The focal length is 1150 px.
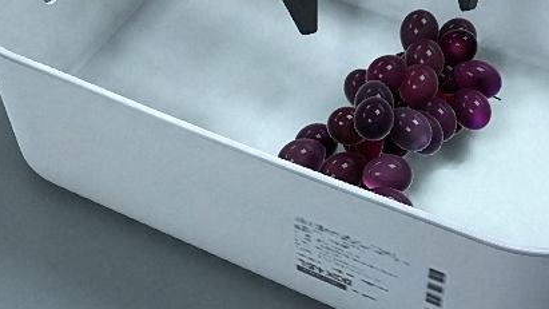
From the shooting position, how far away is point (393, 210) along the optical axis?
15.72 inches

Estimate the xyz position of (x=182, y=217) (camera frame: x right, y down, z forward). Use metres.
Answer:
(-0.039, 0.026, 0.480)

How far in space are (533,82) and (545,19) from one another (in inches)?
1.23

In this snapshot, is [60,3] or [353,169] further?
[60,3]

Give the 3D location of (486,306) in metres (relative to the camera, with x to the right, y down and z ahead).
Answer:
(0.076, 0.055, 0.418)

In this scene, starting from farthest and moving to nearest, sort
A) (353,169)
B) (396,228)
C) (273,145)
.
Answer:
(273,145)
(353,169)
(396,228)

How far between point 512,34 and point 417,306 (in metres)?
0.19

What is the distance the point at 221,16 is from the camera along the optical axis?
608mm

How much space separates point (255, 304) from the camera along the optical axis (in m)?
0.48

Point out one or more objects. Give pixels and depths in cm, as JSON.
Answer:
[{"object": "dark purple grapes", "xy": [398, 99], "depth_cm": 52.5}]

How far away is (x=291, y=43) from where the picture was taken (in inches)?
23.37

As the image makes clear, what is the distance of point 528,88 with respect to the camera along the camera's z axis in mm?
572

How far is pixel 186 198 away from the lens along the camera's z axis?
0.47 metres

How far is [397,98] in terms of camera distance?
0.53 m

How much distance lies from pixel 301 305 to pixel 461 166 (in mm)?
108

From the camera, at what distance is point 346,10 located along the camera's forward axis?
2.010 ft

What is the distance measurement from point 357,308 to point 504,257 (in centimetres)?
8.9

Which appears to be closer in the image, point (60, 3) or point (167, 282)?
point (167, 282)
